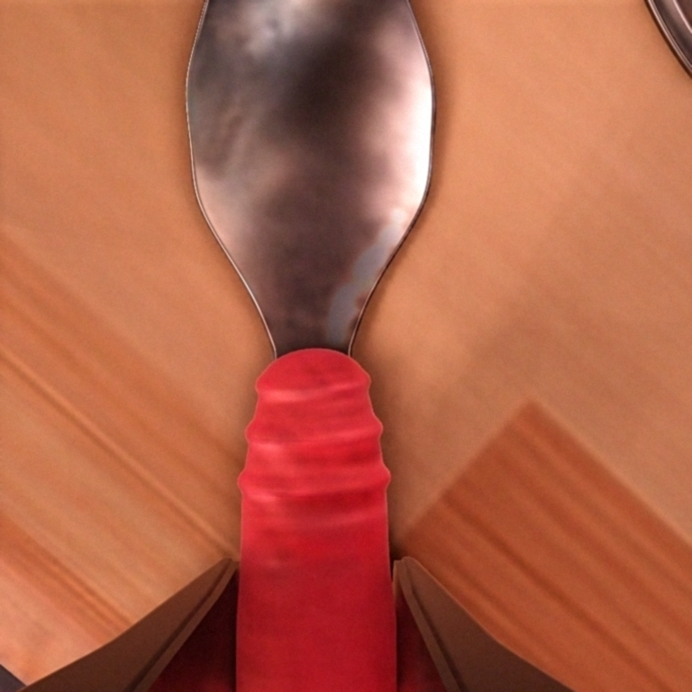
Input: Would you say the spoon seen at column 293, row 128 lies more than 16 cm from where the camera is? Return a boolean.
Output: False
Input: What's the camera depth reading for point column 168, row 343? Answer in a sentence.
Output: Measured from the camera, point column 168, row 343 is 11.3 cm away.
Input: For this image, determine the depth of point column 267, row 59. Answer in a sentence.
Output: In this image, the depth of point column 267, row 59 is roughly 10.4 cm.
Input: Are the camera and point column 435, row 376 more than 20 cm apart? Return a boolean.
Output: False
